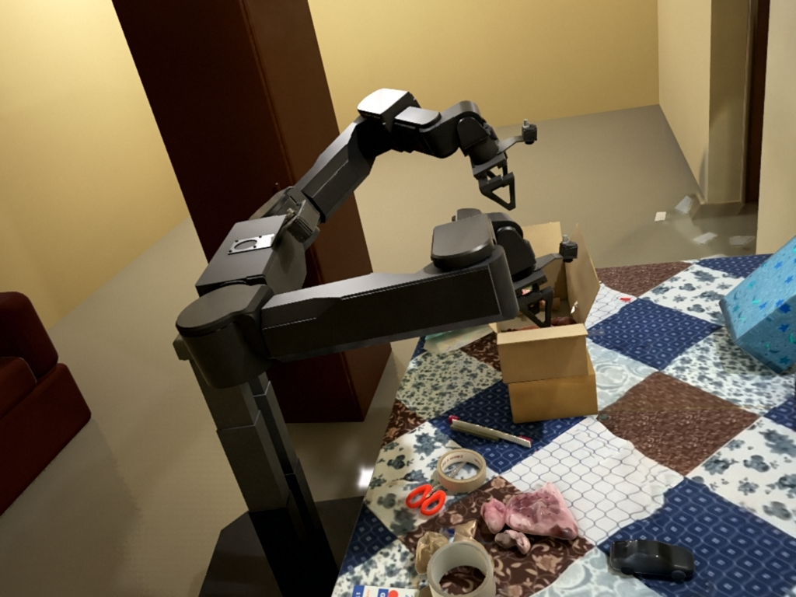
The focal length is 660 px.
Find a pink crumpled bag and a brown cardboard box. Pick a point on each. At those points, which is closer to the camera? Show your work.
Pink crumpled bag: at (548, 503), depth ≈ 99.6 cm
Brown cardboard box: at (561, 396), depth ≈ 116.3 cm
Comparison: 99.6 < 116.3
Answer: pink crumpled bag
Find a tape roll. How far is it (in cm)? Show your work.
Pixel: (481, 464)
Opposite edges: (436, 470), (486, 470)
Size in pixels = 486 - 436 = 50 px
Actual size ≈ 8.1 cm
Distance from the camera = focal length · actual size / size in pixels = 660 · 8.1 / 50 = 106.9 cm
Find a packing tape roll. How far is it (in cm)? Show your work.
Pixel: (462, 553)
Opposite edges: (426, 569), (492, 569)
Size in pixels = 492 - 426 = 66 px
Actual size ≈ 8.7 cm
Distance from the camera = focal length · actual size / size in pixels = 660 · 8.7 / 66 = 87.0 cm
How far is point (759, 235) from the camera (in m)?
2.034
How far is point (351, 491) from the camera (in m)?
2.151
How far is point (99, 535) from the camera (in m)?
2.203
